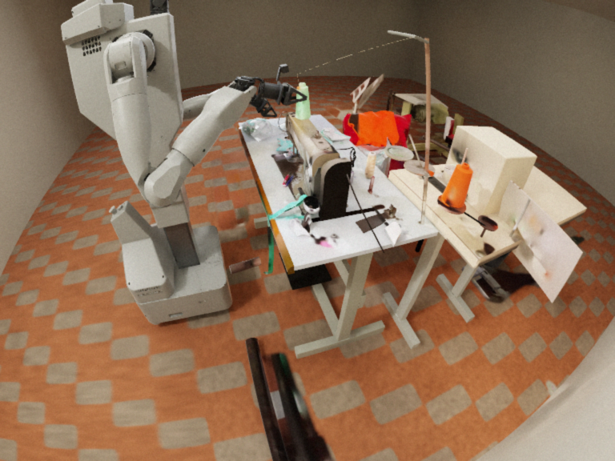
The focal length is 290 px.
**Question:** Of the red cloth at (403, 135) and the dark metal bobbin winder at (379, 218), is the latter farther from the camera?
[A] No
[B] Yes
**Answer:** [A] No

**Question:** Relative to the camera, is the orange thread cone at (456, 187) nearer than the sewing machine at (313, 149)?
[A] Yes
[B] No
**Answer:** [A] Yes

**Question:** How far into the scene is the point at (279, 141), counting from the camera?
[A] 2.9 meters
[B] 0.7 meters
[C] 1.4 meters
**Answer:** [C] 1.4 meters

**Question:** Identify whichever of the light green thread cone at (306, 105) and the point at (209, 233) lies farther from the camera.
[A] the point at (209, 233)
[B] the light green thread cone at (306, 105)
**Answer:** [A] the point at (209, 233)

